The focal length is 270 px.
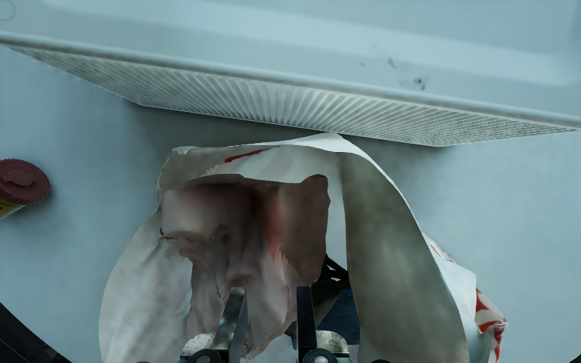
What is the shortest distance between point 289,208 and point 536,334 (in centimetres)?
39.1

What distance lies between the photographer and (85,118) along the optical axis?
292 mm

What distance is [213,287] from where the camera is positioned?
250mm

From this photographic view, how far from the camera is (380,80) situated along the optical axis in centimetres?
14.6

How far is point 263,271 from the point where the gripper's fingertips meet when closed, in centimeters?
7.5

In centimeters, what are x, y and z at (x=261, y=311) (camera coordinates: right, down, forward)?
(-2.3, 10.0, 21.0)

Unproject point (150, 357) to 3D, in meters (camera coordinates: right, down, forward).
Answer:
(-0.138, 0.173, 0.268)

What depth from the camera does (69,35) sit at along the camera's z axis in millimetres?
135

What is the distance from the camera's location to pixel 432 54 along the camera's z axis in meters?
0.148

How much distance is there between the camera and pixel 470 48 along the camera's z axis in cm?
15.1

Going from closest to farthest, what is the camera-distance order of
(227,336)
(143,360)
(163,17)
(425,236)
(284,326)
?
(227,336)
(163,17)
(284,326)
(143,360)
(425,236)

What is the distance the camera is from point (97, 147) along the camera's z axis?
0.297m

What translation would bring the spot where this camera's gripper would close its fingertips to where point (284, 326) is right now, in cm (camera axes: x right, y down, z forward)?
(0.5, 6.1, 9.3)

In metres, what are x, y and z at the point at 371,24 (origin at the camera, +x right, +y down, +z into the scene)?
(0.044, -0.085, 0.147)

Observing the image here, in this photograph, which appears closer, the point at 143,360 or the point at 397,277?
the point at 397,277

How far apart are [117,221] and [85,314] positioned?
0.121 meters

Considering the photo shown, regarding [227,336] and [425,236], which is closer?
[227,336]

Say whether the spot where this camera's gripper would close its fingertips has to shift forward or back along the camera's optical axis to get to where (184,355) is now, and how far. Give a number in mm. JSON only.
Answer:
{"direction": "back", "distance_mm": 37}

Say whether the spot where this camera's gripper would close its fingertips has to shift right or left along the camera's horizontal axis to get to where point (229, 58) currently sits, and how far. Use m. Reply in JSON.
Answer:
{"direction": "left", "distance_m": 0.022}

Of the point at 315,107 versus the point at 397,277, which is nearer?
the point at 397,277

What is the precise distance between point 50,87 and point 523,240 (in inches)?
22.43

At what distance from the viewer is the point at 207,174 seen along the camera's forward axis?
28.1cm

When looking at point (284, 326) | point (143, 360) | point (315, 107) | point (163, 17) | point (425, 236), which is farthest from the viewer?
point (425, 236)

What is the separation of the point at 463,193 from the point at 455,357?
0.769 ft

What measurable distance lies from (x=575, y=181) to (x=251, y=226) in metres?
0.393

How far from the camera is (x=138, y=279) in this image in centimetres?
26.2

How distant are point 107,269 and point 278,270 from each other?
0.782 feet
